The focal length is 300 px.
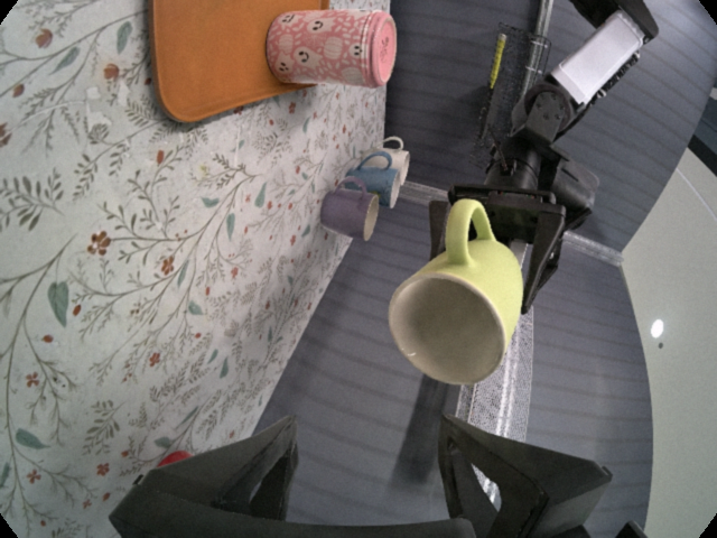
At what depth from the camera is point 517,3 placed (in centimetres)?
44.6

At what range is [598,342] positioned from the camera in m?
0.609

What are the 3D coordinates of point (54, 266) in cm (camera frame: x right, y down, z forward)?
(-19.2, -0.2, 11.8)

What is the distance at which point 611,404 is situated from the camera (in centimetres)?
49.1

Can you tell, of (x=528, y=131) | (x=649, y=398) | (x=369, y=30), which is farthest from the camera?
(x=649, y=398)

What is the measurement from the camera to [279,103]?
0.309 metres

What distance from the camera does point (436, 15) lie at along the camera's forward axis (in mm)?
550

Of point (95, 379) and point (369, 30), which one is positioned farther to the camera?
point (369, 30)

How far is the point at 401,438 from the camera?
1.675ft

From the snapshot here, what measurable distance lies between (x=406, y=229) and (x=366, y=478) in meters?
0.677

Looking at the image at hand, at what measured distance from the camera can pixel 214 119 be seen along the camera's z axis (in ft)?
0.739

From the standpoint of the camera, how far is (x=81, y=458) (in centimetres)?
13.5

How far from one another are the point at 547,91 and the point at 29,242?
17.90 inches

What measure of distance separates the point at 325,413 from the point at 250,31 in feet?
2.010

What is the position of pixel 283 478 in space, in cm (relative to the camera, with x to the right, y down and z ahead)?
(-2.8, 7.9, 9.2)

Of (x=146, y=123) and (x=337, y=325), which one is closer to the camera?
(x=146, y=123)

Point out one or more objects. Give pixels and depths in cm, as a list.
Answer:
- purple mug [346,214]: 50.7 cm
- blue mug [375,184]: 57.3 cm
- pink mug [351,35]: 21.2 cm
- light green mug [455,294]: 25.7 cm

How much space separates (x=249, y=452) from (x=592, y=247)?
111.9 cm
